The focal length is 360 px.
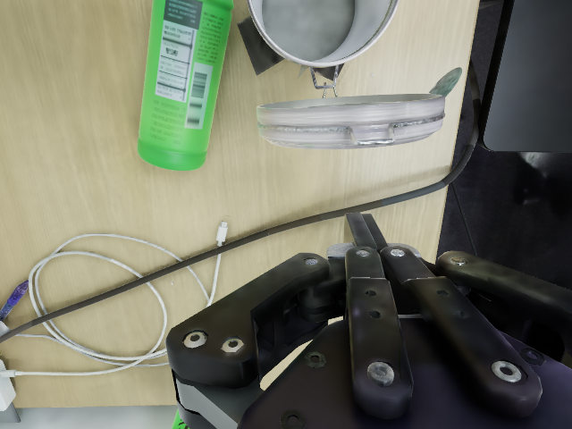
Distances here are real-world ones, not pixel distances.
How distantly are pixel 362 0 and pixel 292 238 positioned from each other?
256mm

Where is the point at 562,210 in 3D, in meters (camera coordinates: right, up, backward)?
(0.956, 0.014, -1.247)

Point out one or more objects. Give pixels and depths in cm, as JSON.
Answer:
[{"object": "black cable", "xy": [309, 221], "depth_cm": 40.5}, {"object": "green tea bottle", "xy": [202, 45], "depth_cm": 29.8}, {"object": "white cable", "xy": [13, 374], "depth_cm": 49.9}, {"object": "purple pen", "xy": [22, 290], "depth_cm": 45.7}]

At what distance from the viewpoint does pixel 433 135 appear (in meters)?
0.39

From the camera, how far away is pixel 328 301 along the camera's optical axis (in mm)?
124

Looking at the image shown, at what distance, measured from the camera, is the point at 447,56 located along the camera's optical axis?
35.8cm

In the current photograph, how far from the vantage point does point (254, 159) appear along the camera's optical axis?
400 millimetres

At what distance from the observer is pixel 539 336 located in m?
0.11

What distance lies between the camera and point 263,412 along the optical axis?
0.237 ft

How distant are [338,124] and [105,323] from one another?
47.6 cm

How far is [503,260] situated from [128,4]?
1419mm

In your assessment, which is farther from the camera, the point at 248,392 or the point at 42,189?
the point at 42,189

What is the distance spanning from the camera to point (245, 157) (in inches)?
15.72

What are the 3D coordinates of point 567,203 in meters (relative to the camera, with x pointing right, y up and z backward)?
(0.963, 0.038, -1.236)

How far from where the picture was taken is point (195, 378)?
0.281 ft

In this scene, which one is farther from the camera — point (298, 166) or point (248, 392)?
point (298, 166)

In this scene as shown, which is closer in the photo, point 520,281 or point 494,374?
point 494,374

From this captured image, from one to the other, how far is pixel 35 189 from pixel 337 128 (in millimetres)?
409
